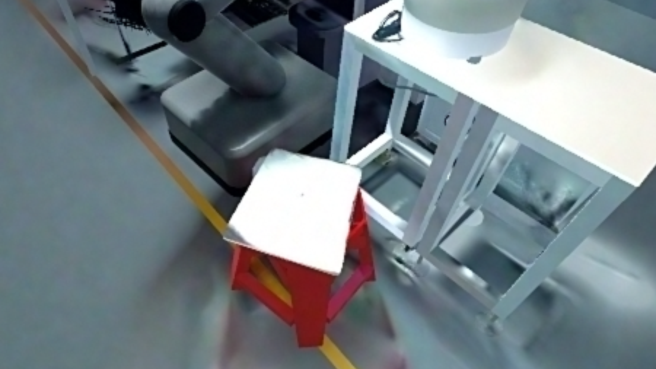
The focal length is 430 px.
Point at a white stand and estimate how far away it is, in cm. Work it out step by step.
Position in the image: (559, 105)
Endpoints: (356, 19), (603, 220)
Apparent size = sqrt((603 - 356)**2 + (220 - 19)**2) = 318 px
True size ~ 70.7 cm
Depth = focal length * true size / apparent size = 430 * 70.7 / 318 = 95.6 cm
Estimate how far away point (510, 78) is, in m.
0.95
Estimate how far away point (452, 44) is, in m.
0.95
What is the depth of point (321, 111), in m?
1.60
